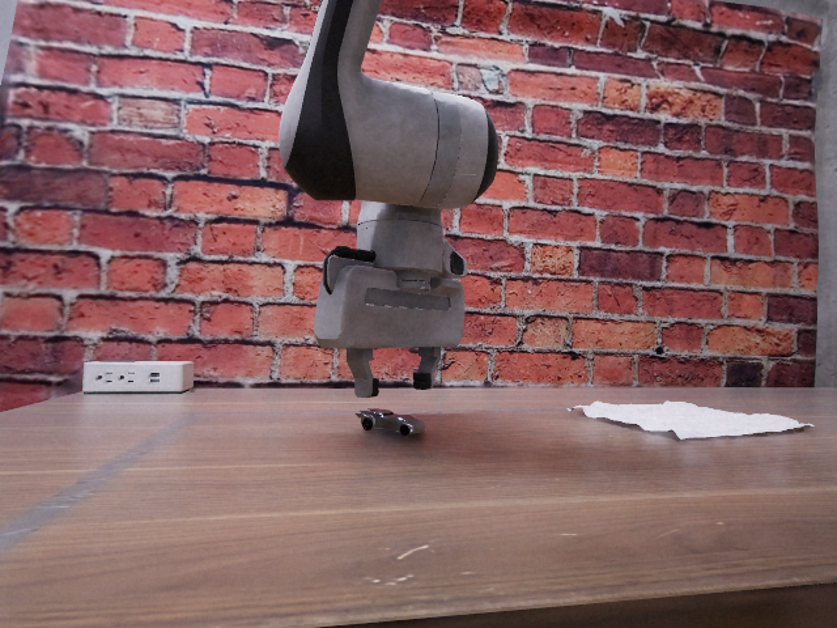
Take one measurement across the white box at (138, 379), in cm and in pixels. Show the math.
Real span ≈ 4.9 cm
Edge pixels: (138, 361), (138, 393)
Apparent span = 393 - 361 = 32 px
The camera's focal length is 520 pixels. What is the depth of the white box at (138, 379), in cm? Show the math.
Depth = focal length · real span / apparent span = 520 · 4.9 / 32 = 79.6 cm
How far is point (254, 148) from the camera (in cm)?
91.6
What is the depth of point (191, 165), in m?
0.89
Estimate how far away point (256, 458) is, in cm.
41.0
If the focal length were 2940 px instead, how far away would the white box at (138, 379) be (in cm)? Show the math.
Depth = focal length · real span / apparent span = 2940 · 4.9 / 32 = 450.2 cm
